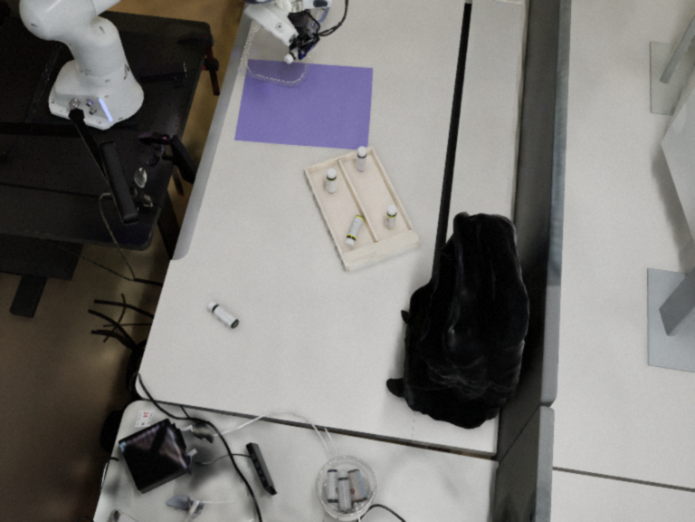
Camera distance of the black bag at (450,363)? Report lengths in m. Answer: 1.46 m
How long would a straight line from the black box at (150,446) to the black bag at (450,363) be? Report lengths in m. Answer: 0.65 m
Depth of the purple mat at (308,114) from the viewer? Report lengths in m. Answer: 2.12 m
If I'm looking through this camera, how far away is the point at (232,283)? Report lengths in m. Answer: 1.90 m
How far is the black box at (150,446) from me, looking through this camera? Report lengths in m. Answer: 1.68 m
